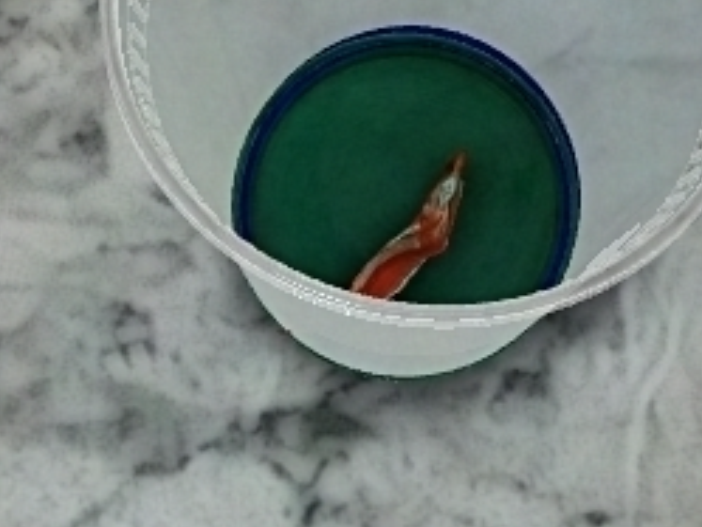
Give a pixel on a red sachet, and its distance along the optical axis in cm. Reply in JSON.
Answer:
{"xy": [415, 243], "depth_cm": 35.1}

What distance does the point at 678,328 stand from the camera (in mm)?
382

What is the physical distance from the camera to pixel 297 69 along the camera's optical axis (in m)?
0.374

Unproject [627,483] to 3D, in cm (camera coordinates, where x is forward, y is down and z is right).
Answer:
(37.1, 5.7, 7.1)

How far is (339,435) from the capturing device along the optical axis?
37.3 cm

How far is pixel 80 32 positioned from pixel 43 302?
0.075 meters

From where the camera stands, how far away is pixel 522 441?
37.4cm

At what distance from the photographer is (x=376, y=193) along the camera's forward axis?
0.368m

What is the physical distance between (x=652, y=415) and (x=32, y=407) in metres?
0.160

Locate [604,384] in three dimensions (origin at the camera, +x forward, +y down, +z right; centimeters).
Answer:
(37.8, 3.2, 6.6)

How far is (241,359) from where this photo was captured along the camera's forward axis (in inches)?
14.89

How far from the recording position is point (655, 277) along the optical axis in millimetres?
385

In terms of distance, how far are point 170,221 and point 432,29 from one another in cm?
8.5

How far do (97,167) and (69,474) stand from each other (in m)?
0.082

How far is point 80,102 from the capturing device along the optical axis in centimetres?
39.5
